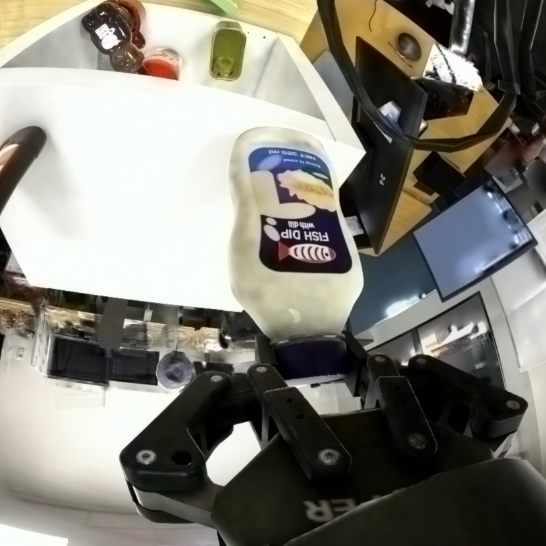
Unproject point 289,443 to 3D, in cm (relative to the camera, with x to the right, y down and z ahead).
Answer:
(0.6, 4.7, 7.5)

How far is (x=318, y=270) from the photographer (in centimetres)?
15.4

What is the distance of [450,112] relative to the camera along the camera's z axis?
92.4 cm

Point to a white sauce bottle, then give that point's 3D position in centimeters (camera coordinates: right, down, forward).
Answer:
(280, 230), at (0.4, -2.3, 16.2)

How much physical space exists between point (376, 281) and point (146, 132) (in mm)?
1817

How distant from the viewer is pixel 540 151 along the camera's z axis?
110.2 cm

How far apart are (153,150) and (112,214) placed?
109mm

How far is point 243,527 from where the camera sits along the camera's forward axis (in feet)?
0.16

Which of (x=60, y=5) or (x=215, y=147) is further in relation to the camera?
(x=60, y=5)

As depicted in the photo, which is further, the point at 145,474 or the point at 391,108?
the point at 391,108

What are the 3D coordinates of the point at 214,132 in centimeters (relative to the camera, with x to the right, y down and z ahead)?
(-4.9, -12.2, 24.2)

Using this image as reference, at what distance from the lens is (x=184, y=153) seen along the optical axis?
0.26 metres

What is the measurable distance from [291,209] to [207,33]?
496 mm

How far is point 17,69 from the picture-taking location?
161mm

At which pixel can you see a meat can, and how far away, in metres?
[223, 46], 0.399 metres

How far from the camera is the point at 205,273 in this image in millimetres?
446

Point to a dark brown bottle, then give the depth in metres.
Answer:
(118, 44), 0.313 metres

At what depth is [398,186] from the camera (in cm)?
64.0

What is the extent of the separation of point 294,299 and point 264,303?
0.050 feet

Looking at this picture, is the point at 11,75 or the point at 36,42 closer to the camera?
the point at 11,75
